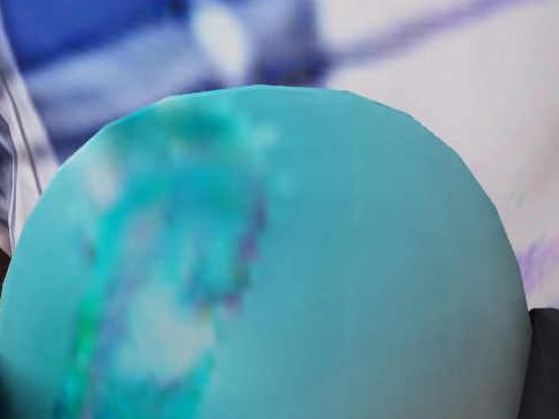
Query: Length of the straight line joining the spot at pixel [355, 232] and the spot at pixel [89, 92]?
A: 5.7 centimetres
B: 3.9 centimetres
C: 12.4 centimetres
D: 8.4 centimetres
Result: D
Query: How do the spot at pixel [203, 264] and the spot at pixel [89, 92] compare, which is closer to the camera?
A: the spot at pixel [203, 264]
B: the spot at pixel [89, 92]
Result: A
Query: how far is the spot at pixel [94, 333] from the spot at pixel [441, 366] in real life
A: 1.8 centimetres
B: 0.9 centimetres
C: 3.6 centimetres
D: 7.3 centimetres
Result: C
Query: What distance separates the spot at pixel [355, 232] from the camera?
A: 4.0 centimetres
B: 13.3 centimetres
C: 2.2 centimetres
D: 7.3 centimetres
Result: D
Query: What's the depth of the spot at pixel [353, 148] in this frame?
A: 6.9 centimetres
B: 11.8 centimetres
Result: A
Query: distance camera the spot at pixel [441, 366]
A: 8.2 centimetres
B: 5.4 centimetres
Result: A
